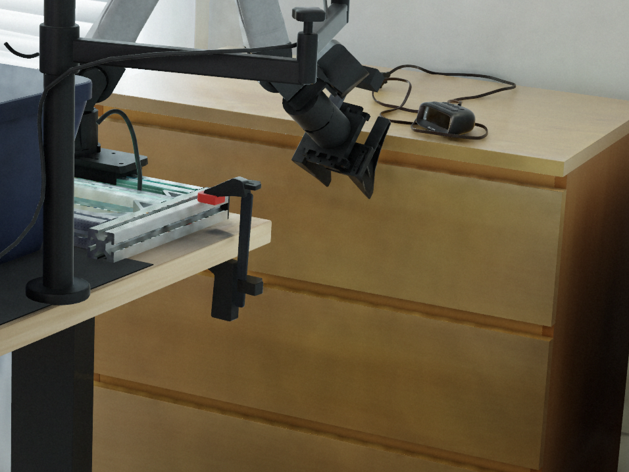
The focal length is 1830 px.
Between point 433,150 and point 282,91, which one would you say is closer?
point 282,91

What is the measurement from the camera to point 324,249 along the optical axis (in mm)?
2830

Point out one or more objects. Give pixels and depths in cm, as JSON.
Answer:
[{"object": "black power cord", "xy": [458, 101], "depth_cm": 291.1}]

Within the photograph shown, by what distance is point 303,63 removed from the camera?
1.904 m

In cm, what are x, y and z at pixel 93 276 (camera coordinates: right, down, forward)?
(-25.8, 4.7, 213.5)

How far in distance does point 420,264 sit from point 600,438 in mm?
538

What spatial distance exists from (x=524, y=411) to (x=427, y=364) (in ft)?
0.543

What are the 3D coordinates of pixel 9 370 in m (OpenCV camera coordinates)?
(-0.535, 0.237, 3.225)

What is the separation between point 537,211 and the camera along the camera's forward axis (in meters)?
2.660

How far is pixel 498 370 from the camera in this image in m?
2.749

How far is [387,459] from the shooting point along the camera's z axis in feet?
9.412

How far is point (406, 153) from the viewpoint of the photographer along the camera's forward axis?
9.026 ft

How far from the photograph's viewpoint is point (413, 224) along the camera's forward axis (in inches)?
108.37

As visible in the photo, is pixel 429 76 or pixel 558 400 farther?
pixel 429 76

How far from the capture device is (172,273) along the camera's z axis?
223.1 centimetres

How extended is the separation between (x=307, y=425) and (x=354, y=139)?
21.80 inches

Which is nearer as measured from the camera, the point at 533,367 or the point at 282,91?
the point at 282,91

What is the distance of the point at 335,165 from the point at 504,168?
0.261 meters
